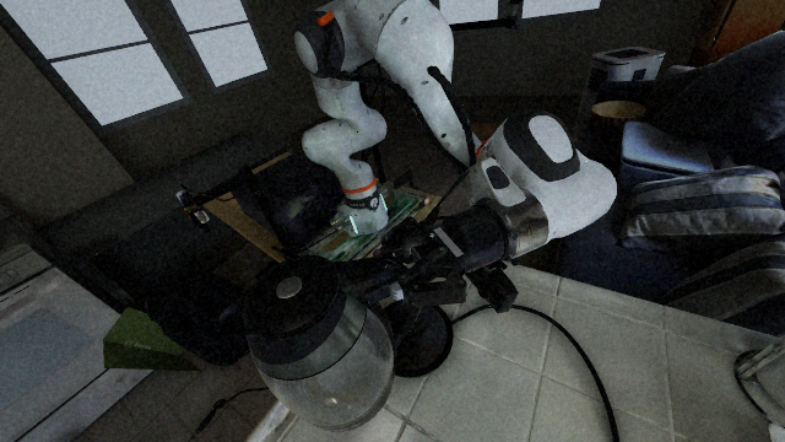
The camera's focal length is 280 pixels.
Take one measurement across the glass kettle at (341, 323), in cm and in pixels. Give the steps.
Physical span ≈ 19.0 cm
Opposite edges: (270, 390), (405, 265)
Span in pixels = √((405 − 270)² + (390 − 265)²) = 184 px
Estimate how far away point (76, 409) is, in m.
1.339
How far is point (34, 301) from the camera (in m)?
1.155
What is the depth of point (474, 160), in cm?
40.3
